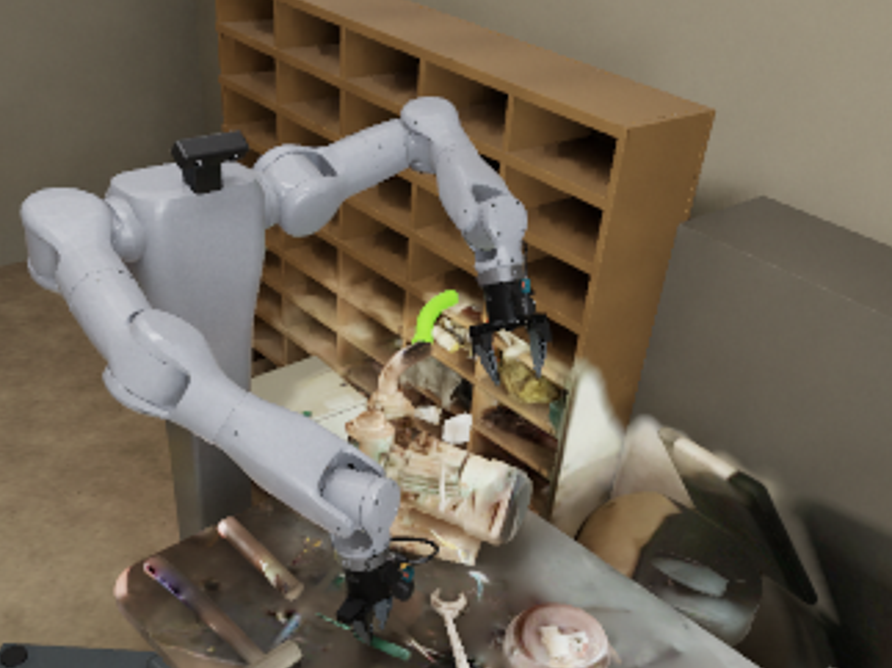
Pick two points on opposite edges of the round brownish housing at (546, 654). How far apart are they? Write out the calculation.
Real size: about 15.4 cm
Edge pixels: (503, 654), (609, 654)
Size in the image = 609 - 503 = 106 px
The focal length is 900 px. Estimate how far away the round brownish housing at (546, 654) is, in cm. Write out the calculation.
Depth = focal length * real size / size in the image = 900 * 15.4 / 106 = 130.8 cm
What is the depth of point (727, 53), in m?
2.310
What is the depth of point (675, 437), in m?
2.051
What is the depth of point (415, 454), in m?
1.489
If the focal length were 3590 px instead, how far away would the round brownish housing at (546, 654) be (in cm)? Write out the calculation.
Depth = focal length * real size / size in the image = 3590 * 15.4 / 106 = 521.6 cm
